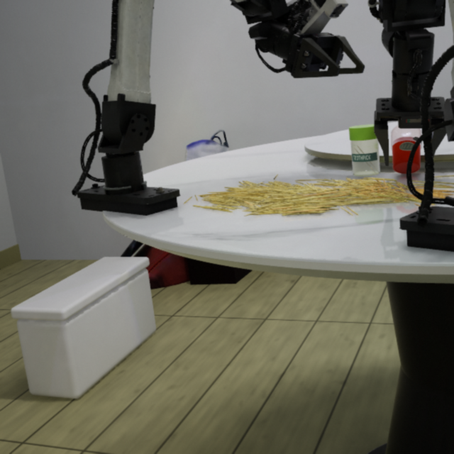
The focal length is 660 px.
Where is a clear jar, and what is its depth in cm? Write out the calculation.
Pixel: (367, 150)
Edges: (364, 140), (367, 175)
Size in pixels = sqrt((367 - 364)**2 + (175 - 140)**2) = 35 px
True size ~ 6.0 cm
Distance from the camera = focal length * true size / size in pixels = 660 * 6.0 / 35 = 113.1 cm
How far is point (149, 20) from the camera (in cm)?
103.6
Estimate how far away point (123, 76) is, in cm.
102.2
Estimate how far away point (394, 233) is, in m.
0.74
